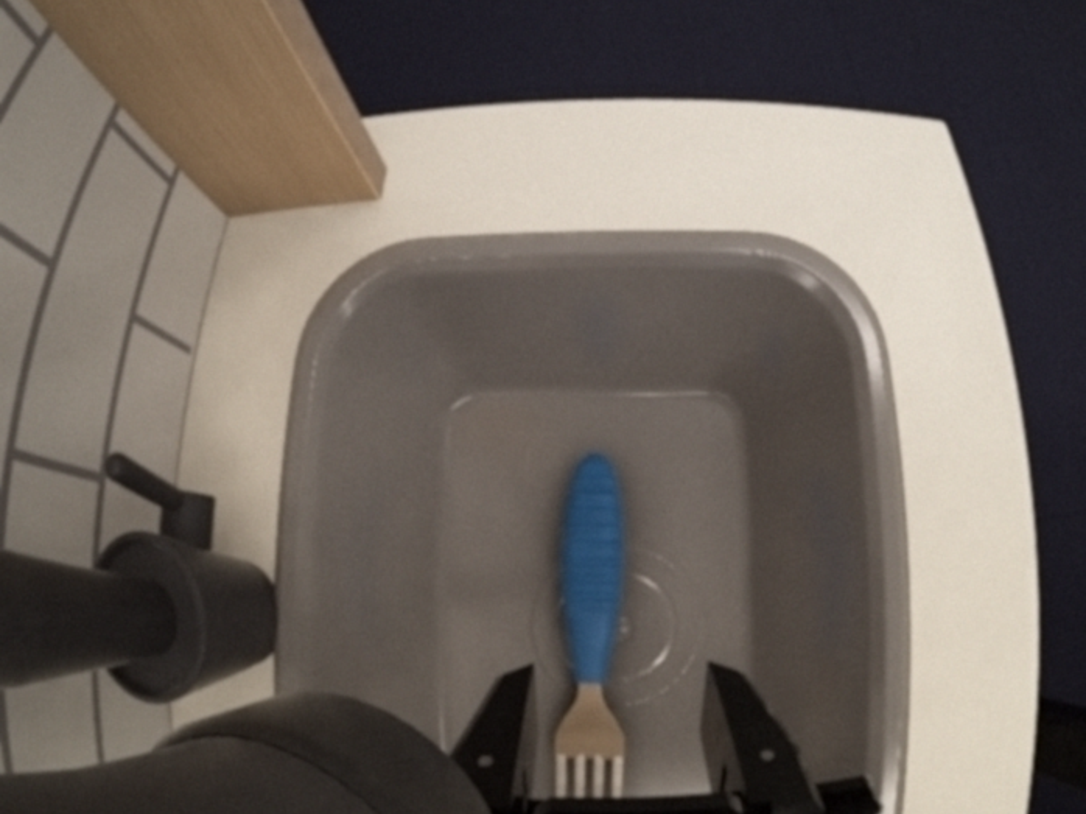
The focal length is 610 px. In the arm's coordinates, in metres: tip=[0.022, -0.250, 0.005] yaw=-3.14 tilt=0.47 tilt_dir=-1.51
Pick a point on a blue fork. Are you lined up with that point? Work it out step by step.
Blue fork: pixel (587, 726)
Spot straight below the gripper: (619, 656)
Offset right in the picture ≈ -0.012 m
Offset up in the picture ≈ -0.026 m
Picture right, in the arm's axes = (cos(yaw), sin(yaw)) = (cos(-3.14), sin(-3.14)) = (-1.000, -0.002)
Picture up, in the arm's axes = (-sin(yaw), cos(yaw)) = (0.002, -1.000)
Move = offset right × picture right + offset up × picture up = -0.012 × (-1.000, -0.002) + (-0.026) × (0.002, -1.000) = (0.012, 0.026) m
Target = tip + move = (0.022, -0.250) + (0.012, 0.026) = (0.034, -0.224) m
Distance to move = √(0.012² + 0.026²) = 0.029 m
Lined up (within 0.02 m)? 0.029 ≥ 0.02, so no
